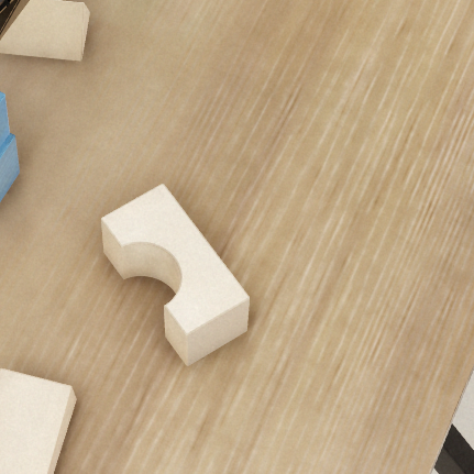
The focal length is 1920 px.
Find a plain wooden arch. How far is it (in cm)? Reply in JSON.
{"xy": [130, 246], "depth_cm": 75.0}
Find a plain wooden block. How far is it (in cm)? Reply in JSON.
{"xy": [18, 415], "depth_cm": 72.5}
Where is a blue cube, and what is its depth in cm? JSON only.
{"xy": [7, 161], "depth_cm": 77.7}
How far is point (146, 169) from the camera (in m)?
0.797
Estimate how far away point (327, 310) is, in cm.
76.3
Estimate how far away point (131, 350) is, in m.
0.756
